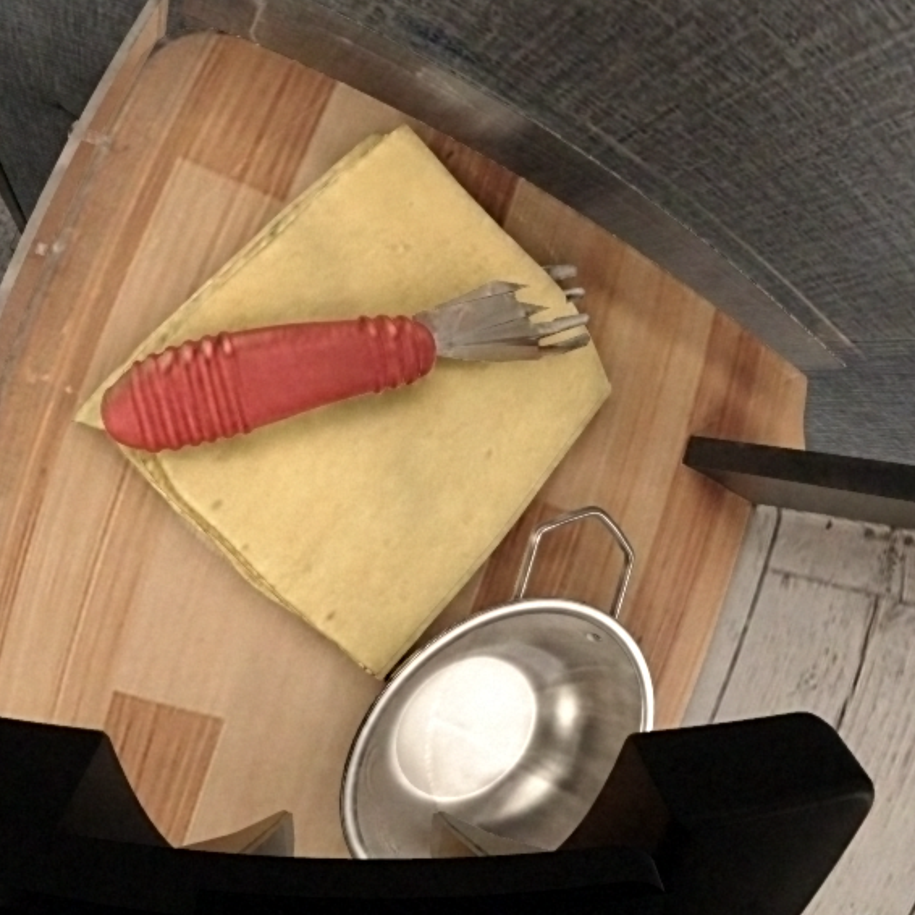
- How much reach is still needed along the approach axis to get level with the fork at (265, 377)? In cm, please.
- ~4.3 cm
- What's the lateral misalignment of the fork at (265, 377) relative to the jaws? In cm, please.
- left by 2.2 cm
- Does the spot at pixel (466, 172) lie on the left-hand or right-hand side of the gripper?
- right
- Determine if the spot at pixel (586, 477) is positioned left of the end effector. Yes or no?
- no
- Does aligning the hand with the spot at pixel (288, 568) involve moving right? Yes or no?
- no
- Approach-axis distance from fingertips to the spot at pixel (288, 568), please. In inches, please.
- ~1.7 in
